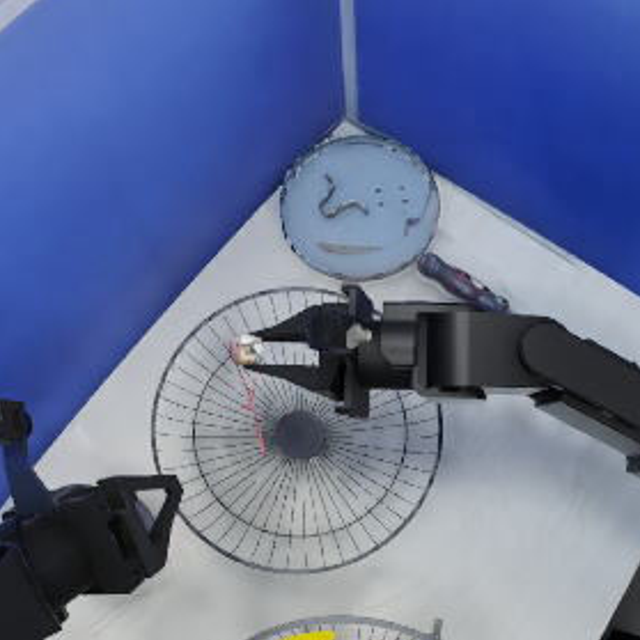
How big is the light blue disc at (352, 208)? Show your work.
Actual size ≈ 20.1 cm
Endpoints: (277, 208), (440, 208)
Size in the image = 440 − 277 = 163 px
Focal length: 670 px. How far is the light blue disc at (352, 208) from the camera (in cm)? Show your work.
Distance from the camera = focal length × actual size ÷ size in the image = 670 × 20.1 ÷ 163 = 82.6 cm
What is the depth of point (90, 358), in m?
0.656
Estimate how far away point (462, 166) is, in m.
0.796
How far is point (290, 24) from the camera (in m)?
0.622
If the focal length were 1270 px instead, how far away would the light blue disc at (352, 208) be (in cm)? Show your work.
Distance from the camera = focal length × actual size ÷ size in the image = 1270 × 20.1 ÷ 163 = 156.6 cm
